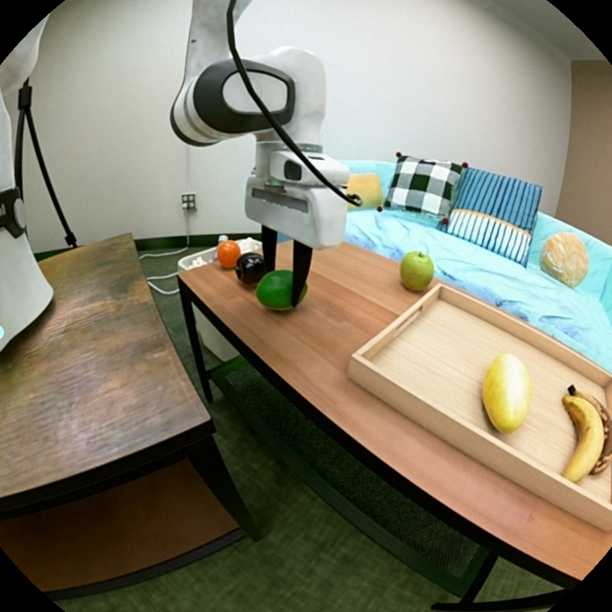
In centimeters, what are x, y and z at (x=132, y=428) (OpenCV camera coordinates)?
(-10.9, 7.7, 13.2)

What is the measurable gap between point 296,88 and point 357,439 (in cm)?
38.5

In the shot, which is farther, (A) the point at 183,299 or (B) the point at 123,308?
(A) the point at 183,299

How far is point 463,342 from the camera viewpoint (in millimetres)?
376

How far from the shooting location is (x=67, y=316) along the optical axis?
216mm

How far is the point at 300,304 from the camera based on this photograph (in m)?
0.459

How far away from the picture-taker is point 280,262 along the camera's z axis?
0.609 metres

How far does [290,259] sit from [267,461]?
53.7 cm

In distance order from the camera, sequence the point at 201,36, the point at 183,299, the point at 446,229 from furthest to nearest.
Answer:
the point at 446,229
the point at 183,299
the point at 201,36

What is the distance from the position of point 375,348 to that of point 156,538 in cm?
53.2

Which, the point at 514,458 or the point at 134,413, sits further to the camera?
the point at 514,458

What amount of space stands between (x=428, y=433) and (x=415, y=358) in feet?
0.378

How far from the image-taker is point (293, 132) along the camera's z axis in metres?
0.265

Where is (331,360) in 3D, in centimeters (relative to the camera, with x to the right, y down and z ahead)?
(3.4, 7.2, 34.6)

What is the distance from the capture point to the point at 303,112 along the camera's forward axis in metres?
0.253

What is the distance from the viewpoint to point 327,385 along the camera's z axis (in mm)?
309

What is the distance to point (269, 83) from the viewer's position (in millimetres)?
203
